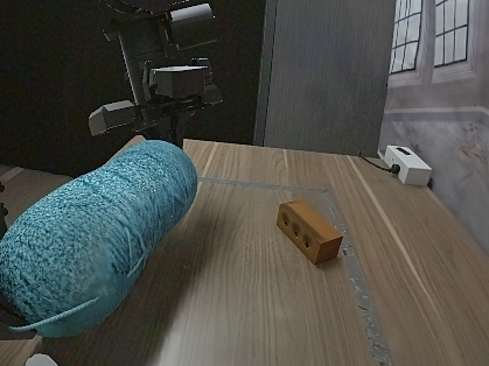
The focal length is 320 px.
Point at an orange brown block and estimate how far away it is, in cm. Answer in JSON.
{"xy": [308, 225], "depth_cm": 41.2}
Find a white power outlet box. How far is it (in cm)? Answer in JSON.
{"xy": [403, 156], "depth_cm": 66.9}
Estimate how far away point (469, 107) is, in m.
0.48
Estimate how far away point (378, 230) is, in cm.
46.8
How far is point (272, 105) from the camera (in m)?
1.98
